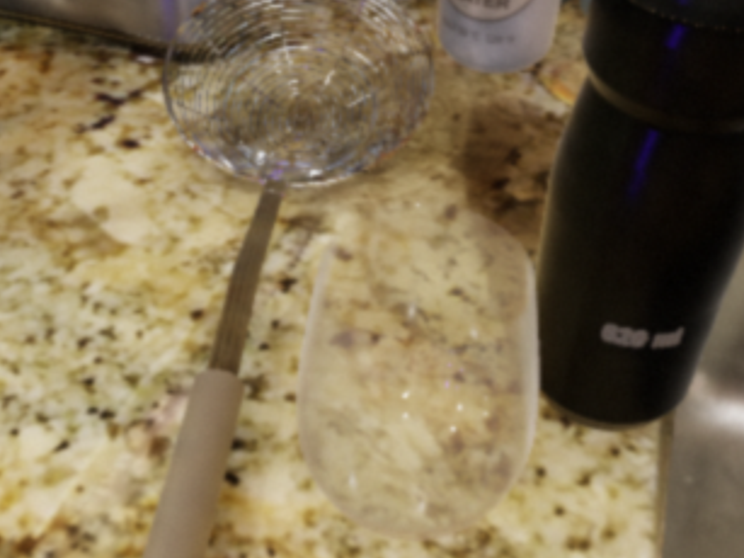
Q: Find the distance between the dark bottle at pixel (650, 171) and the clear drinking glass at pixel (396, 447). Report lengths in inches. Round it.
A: 4 inches.
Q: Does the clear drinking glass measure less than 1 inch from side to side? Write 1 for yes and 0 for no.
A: 0
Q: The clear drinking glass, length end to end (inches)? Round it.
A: 4 inches.
